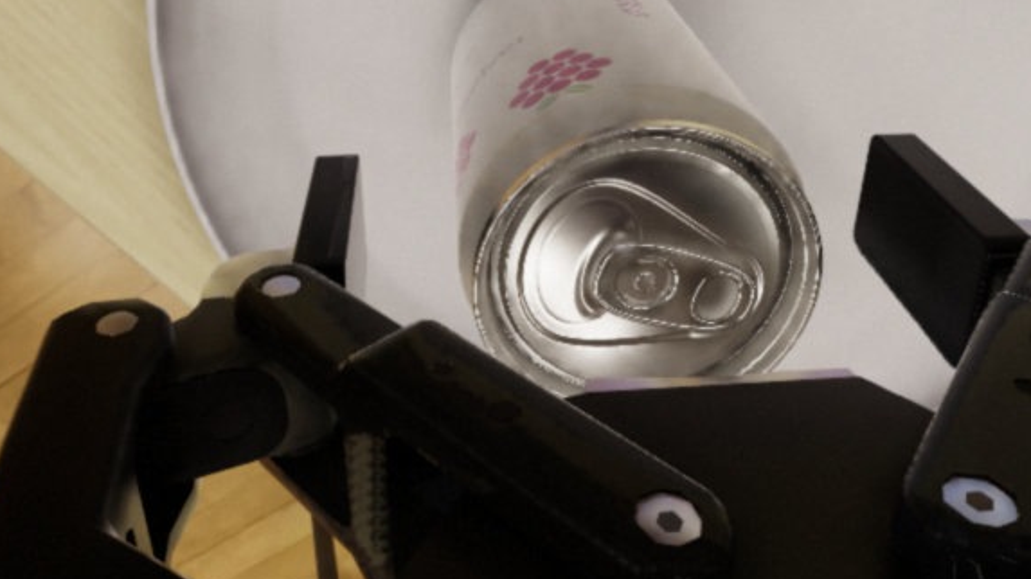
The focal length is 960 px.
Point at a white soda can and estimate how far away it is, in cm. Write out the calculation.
Pixel: (610, 132)
Edge pixels: (455, 191), (786, 150)
Apparent span = √((786 − 455)² + (191 − 150)²) = 334 px
Real span ≈ 5.2 cm
Depth = focal length × real span / apparent span = 960 × 5.2 / 334 = 14.9 cm
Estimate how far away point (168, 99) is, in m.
0.229
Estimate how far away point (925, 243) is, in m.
0.143
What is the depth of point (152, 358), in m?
0.105
